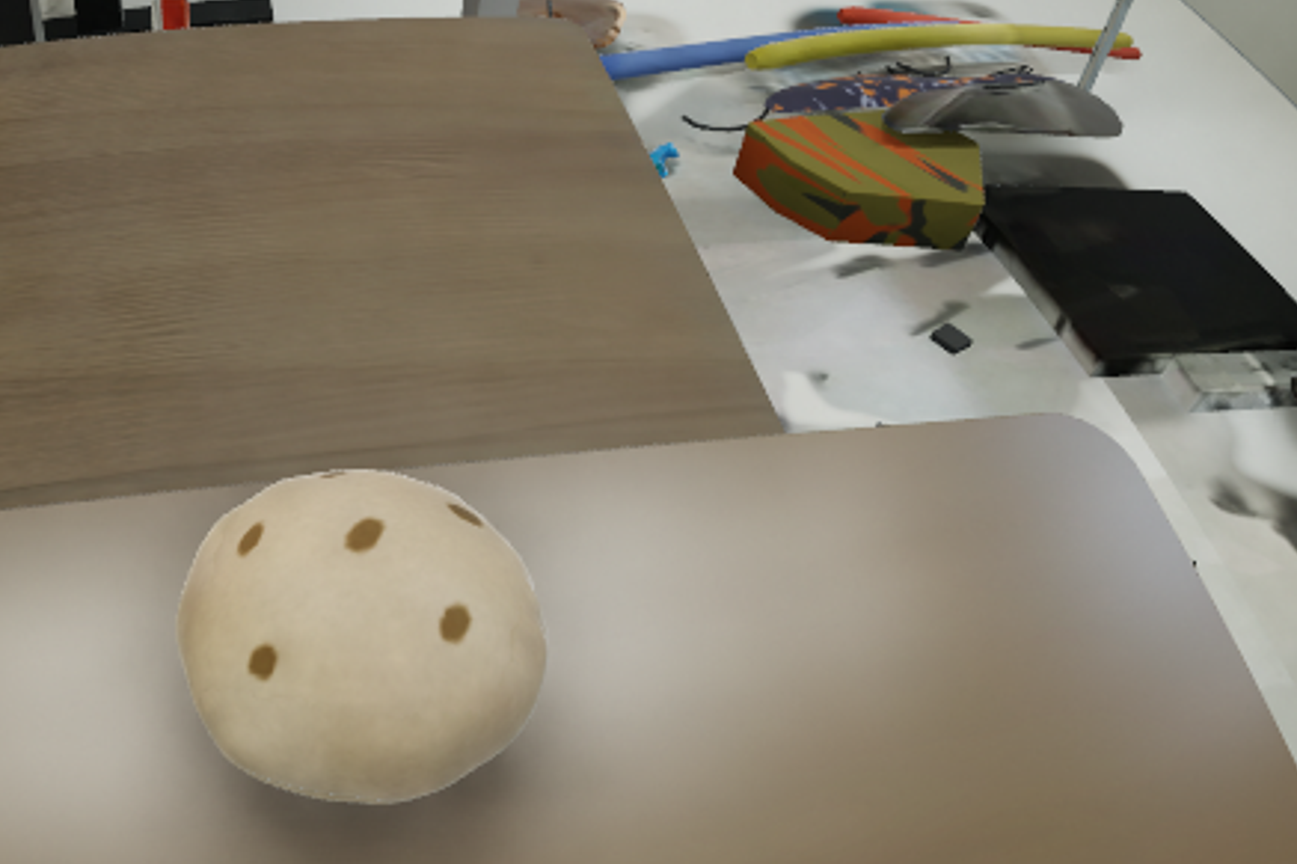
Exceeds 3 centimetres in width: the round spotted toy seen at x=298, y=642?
yes
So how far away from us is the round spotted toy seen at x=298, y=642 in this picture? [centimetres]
Estimated at 13.6 centimetres.
